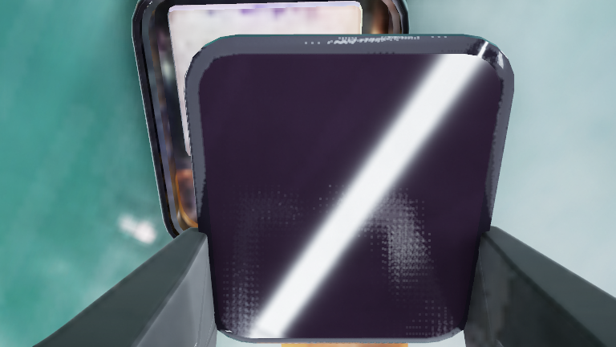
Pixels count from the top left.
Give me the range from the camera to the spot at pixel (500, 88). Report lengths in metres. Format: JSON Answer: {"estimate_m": 0.069}
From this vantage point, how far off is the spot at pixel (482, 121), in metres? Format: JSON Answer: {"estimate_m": 0.071}
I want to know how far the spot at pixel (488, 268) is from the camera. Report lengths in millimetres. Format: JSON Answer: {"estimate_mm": 76}
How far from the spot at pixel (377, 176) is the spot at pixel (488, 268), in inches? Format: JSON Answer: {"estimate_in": 0.6}
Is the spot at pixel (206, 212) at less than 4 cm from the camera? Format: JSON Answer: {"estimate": false}
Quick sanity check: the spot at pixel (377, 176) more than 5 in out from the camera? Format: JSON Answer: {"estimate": false}
